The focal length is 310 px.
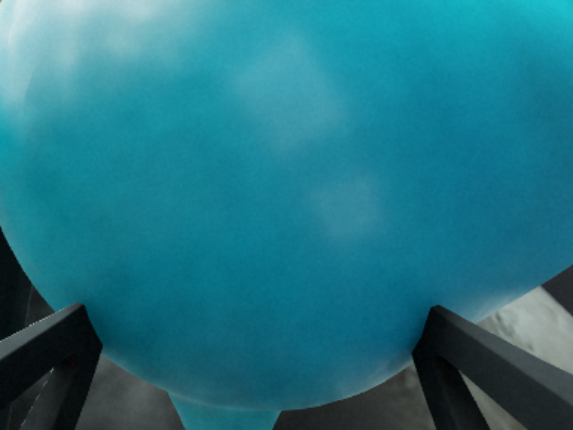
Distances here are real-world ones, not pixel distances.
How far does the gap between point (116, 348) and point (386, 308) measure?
2.87 inches

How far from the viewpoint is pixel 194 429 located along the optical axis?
0.530ft

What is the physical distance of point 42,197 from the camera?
0.068 meters

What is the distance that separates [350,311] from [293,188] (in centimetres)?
3.2

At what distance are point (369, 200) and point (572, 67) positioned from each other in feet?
0.356

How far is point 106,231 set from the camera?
64mm

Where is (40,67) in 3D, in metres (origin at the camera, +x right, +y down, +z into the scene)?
(-0.057, -0.034, 0.066)

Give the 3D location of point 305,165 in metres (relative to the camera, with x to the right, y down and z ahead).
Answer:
(0.003, -0.010, 0.062)

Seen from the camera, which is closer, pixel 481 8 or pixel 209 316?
pixel 209 316

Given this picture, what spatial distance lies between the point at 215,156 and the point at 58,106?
39 millimetres

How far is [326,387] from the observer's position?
8.5 centimetres

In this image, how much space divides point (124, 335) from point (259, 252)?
0.045 metres

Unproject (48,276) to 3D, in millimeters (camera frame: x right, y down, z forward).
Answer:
(-65, 17, 77)

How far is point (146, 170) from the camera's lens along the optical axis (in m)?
0.060

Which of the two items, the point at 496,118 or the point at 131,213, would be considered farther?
the point at 496,118

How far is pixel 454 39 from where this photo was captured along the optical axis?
8.3 centimetres

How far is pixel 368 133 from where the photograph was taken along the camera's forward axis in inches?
2.56

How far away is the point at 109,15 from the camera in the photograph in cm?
6.3

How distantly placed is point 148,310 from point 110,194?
2.8cm

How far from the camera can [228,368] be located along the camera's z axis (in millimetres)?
75
